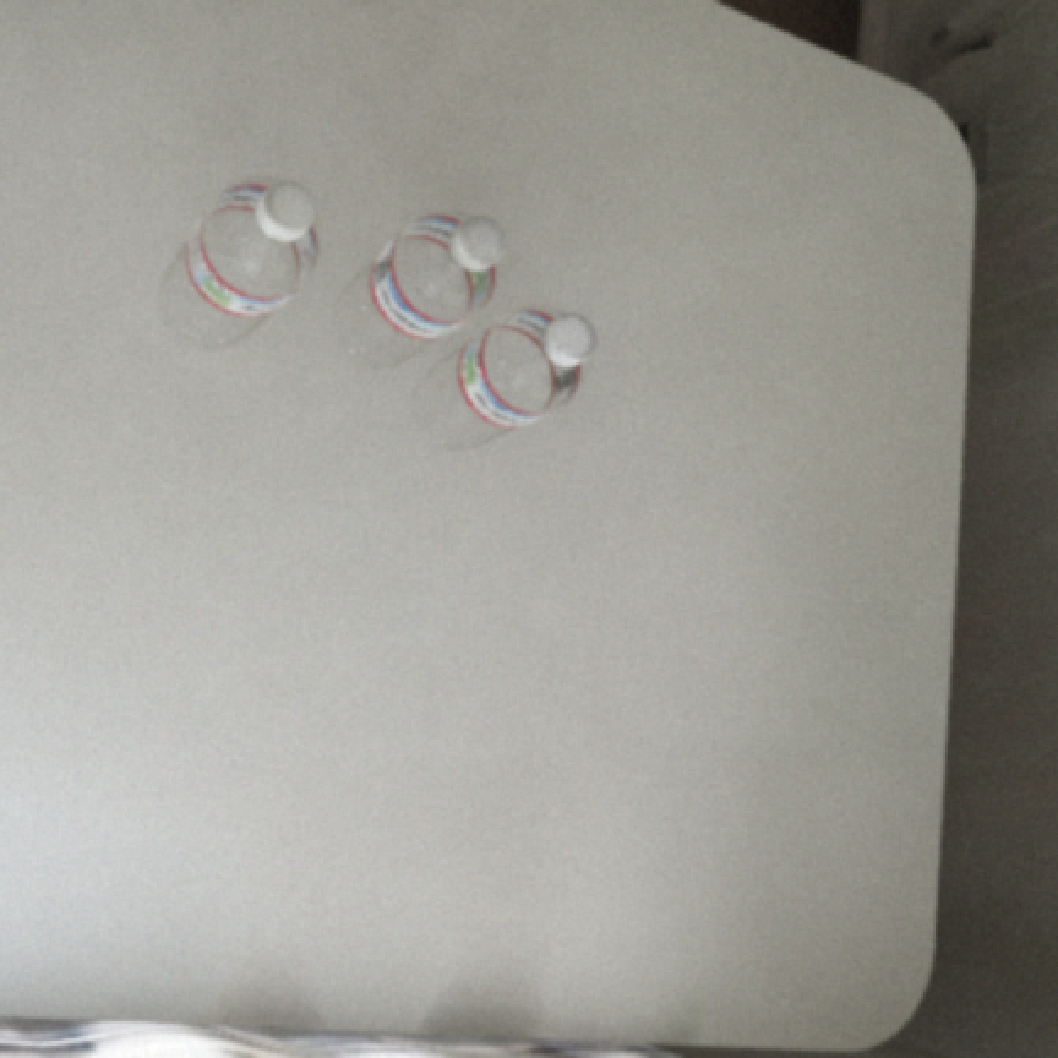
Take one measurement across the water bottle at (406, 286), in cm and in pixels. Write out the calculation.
Physical span ~ 6.2 cm
Opposite edges: (379, 253), (447, 335)
Span in the image = sqrt((447 - 379)**2 + (335 - 253)**2) = 107 px
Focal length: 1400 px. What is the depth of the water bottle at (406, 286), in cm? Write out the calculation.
Distance from the camera = focal length * physical span / span in the image = 1400 * 6.2 / 107 = 81.1 cm
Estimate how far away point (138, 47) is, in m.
0.89
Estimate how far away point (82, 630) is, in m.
0.83
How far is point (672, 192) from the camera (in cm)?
107.8
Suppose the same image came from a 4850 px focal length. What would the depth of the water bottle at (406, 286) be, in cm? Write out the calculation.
Distance from the camera = focal length * physical span / span in the image = 4850 * 6.2 / 107 = 281.0 cm
